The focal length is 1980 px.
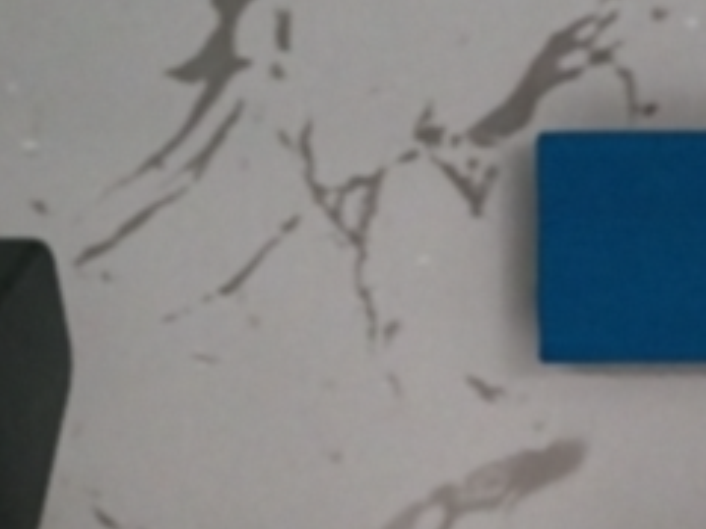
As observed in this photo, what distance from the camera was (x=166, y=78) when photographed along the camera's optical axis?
179 millimetres

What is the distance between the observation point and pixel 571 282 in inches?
6.54

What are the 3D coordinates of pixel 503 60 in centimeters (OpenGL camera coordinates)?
(1.3, 1.8, -17.4)

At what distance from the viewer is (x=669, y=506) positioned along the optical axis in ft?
0.56

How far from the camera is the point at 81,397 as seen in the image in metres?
0.18

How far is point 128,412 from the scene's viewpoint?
0.584 feet

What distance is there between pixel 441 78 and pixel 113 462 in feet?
0.14

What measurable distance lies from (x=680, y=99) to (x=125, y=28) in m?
0.05

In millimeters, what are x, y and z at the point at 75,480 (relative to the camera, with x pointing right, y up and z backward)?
(-24, -19, -179)

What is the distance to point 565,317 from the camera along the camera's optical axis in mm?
166

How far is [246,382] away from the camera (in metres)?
0.18

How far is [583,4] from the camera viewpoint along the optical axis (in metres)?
0.17

